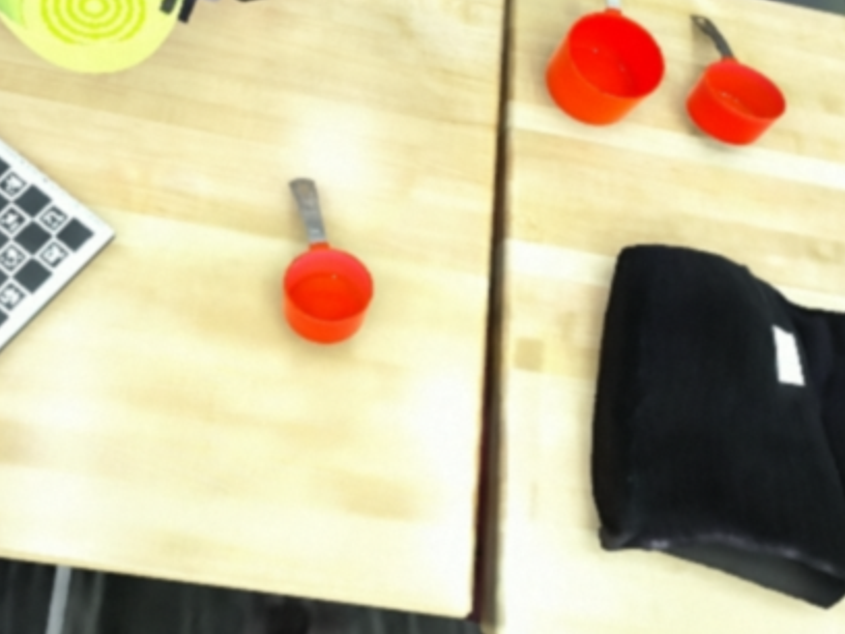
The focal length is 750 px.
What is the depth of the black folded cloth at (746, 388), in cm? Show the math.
True size: about 21.4 cm
Opposite edges: (728, 573), (758, 277)
Apparent size = sqrt((758 - 728)^2 + (573 - 277)^2) = 298 px
Depth = focal length * true size / apparent size = 750 * 21.4 / 298 = 53.9 cm
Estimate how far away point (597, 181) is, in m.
0.634
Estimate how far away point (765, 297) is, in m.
0.576
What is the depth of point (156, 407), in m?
0.504
